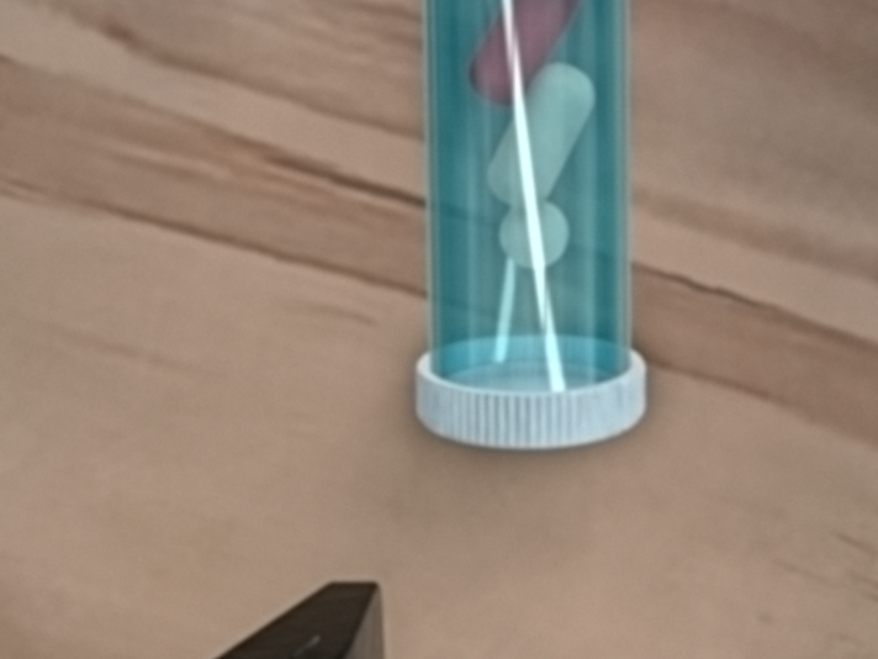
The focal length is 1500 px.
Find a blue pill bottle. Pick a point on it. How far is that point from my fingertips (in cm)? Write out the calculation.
Where the fingertips would meet: at (720, 657), depth ≈ 10.9 cm
Blue pill bottle: at (525, 232), depth ≈ 15.9 cm
Forward = object depth - fingertip depth = 15.9 - 10.9 = 5.0 cm
Right of the fingertips ≈ -1.6 cm
Down from the fingertips ≈ -3.3 cm
Distance = √(forward² + right² + down²) = √(5.0² + (-1.6)² + (-3.3)²) = 6.2 cm
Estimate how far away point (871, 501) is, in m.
0.193
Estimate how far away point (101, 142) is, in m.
0.182
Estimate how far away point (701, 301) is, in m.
0.186
